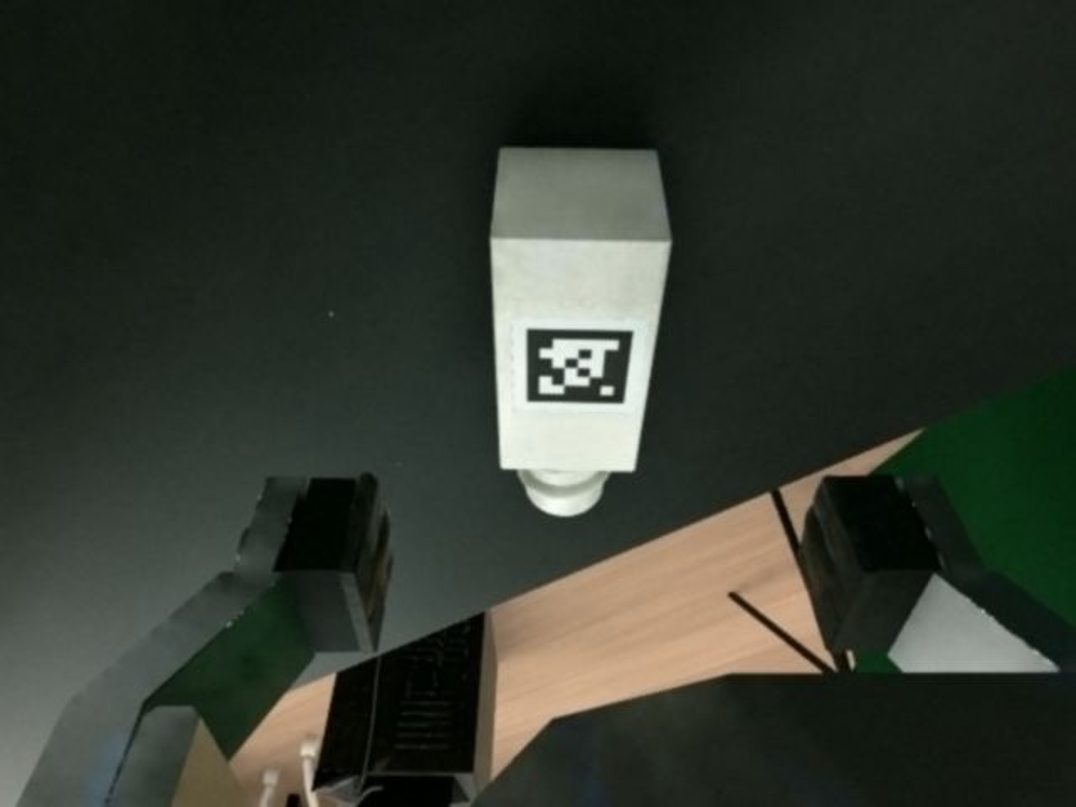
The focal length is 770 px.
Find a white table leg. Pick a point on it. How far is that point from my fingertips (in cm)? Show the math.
Where the fingertips would meet: pixel (597, 504), depth ≈ 10.8 cm
White table leg: pixel (577, 311), depth ≈ 13.8 cm
Ahead = object depth − fingertip depth = 13.8 − 10.8 = 3.0 cm
Right of the fingertips ≈ -0.1 cm
Down from the fingertips ≈ -3.1 cm
Total distance = √(ahead² + right² + down²) = √(3.0² + (-0.1)² + (-3.1)²) = 4.3 cm
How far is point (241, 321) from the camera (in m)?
0.181
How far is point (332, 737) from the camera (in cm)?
145.0
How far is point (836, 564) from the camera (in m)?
0.097
